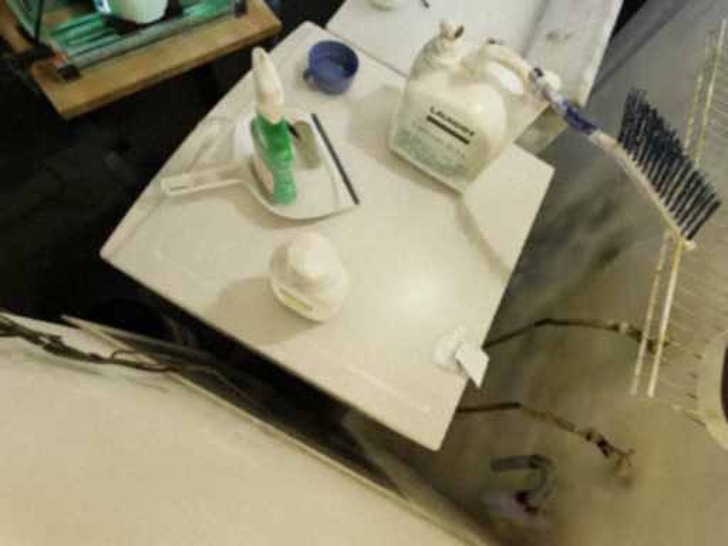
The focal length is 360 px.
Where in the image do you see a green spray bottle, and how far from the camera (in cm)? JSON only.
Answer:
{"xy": [279, 186], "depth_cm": 65.2}

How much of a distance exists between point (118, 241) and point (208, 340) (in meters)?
1.03

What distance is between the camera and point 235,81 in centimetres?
195.0

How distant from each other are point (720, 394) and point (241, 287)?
0.66m

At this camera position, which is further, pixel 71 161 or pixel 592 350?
pixel 71 161

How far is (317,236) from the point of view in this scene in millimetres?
463

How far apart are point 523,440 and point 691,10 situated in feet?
4.75

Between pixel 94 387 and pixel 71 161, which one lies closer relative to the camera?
pixel 94 387

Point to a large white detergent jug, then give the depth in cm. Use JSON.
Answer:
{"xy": [454, 105], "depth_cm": 60.0}

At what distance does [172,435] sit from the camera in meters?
0.35

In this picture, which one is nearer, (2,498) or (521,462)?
(2,498)

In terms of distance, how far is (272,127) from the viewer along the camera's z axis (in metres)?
0.54

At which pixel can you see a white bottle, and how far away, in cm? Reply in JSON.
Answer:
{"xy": [327, 300], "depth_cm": 51.5}

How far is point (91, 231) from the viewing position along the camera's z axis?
1607 mm

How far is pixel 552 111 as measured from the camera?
856 mm

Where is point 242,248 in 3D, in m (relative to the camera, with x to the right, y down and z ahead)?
(-0.223, -0.046, 0.669)

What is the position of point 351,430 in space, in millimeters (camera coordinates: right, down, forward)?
(-52, 683, 1581)

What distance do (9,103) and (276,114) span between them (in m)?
2.04

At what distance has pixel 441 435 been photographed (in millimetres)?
640

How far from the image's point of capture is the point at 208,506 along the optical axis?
9.86 inches
